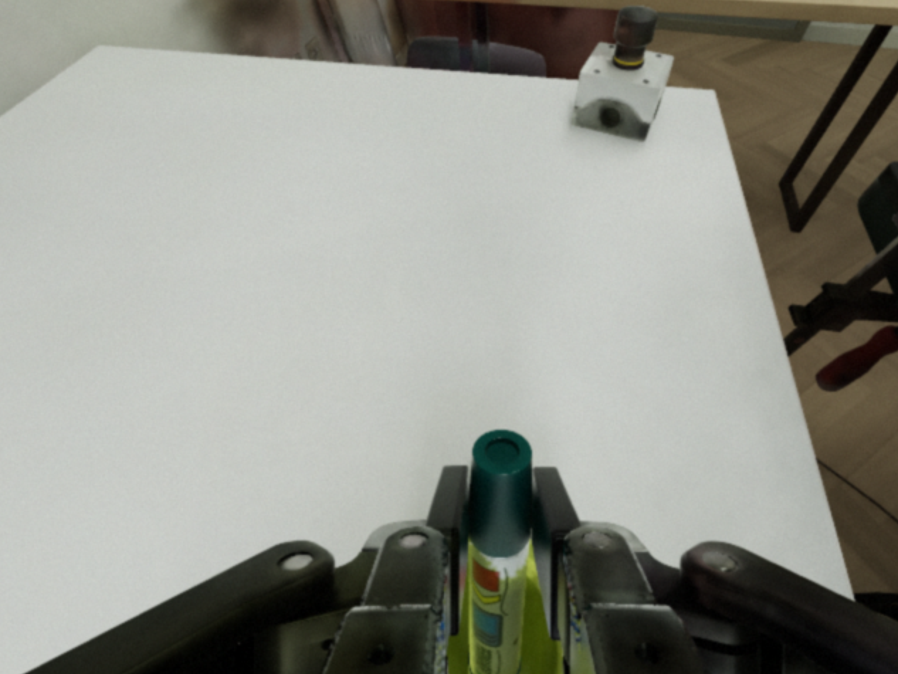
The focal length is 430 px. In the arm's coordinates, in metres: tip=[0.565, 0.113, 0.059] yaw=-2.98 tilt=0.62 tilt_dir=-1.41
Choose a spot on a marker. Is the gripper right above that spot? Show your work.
Marker: at (490, 656)
Spot straight below the gripper: (499, 509)
Gap right in the image: about -0.003 m
Gap up in the image: about -0.037 m
Image right, in the arm's axes = (cos(yaw), sin(yaw)) = (cos(-2.98), sin(-2.98)) = (-0.987, -0.161)
Image up, in the arm's axes = (-sin(yaw), cos(yaw)) = (0.161, -0.987)
Move = gap right * image right + gap up * image up = -0.003 * (-0.987, -0.161) + (-0.037) * (0.161, -0.987) = (-0.003, 0.037) m
New position = tip + move = (0.565, 0.113) + (-0.003, 0.037) = (0.562, 0.150) m
Length of the move = sqrt((-0.003)^2 + 0.037^2) = 0.037 m
Lined up (within 0.02 m)? 0.037 >= 0.02, so no
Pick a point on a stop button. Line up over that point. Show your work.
Stop button: at (606, 85)
Spot straight below the gripper: (499, 509)
Gap right in the image: about 0.111 m
Gap up in the image: about 0.403 m
Image right, in the arm's axes = (cos(yaw), sin(yaw)) = (cos(-2.98), sin(-2.98)) = (-0.987, -0.161)
Image up, in the arm's axes = (-sin(yaw), cos(yaw)) = (0.161, -0.987)
Move = gap right * image right + gap up * image up = 0.111 * (-0.987, -0.161) + 0.403 * (0.161, -0.987) = (-0.045, -0.416) m
New position = tip + move = (0.565, 0.113) + (-0.045, -0.416) = (0.520, -0.303) m
Length of the move = sqrt((-0.045)^2 + (-0.416)^2) = 0.418 m
Lined up before the move (within 0.02 m)? 0.418 >= 0.02, so no
